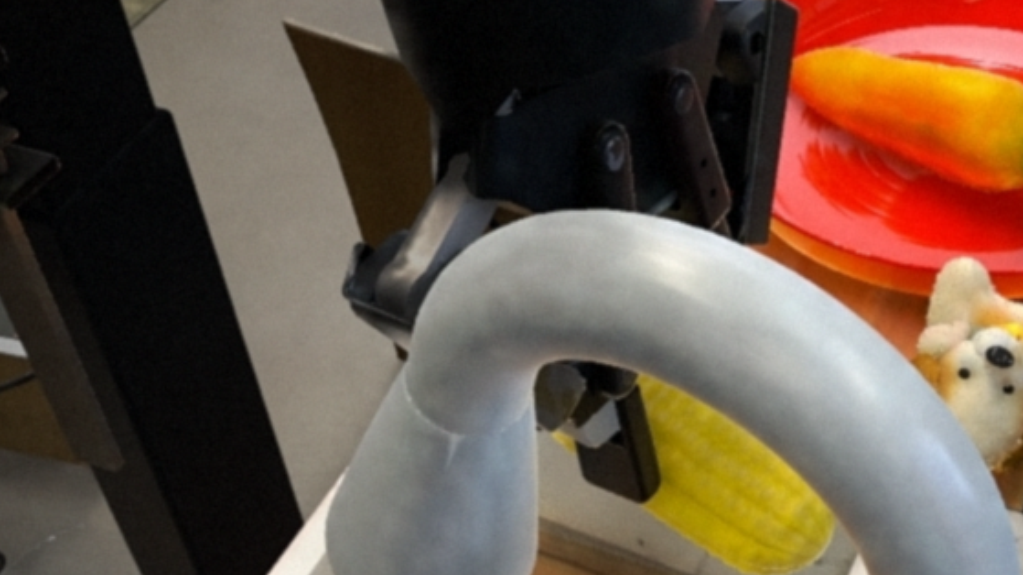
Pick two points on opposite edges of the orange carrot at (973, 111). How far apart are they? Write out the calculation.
Physical size ≈ 3.7 cm
Edges: (932, 171), (999, 75)
Size in pixels = √((999 − 932)² + (171 − 75)²) = 117 px
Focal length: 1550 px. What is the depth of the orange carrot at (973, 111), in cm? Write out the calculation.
Depth = focal length × physical size / size in pixels = 1550 × 3.7 / 117 = 49.0 cm
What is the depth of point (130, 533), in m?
0.787
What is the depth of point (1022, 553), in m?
0.426
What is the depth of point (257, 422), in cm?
79.6
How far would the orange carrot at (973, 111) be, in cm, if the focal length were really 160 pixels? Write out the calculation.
Depth = focal length × physical size / size in pixels = 160 × 3.7 / 117 = 5.1 cm
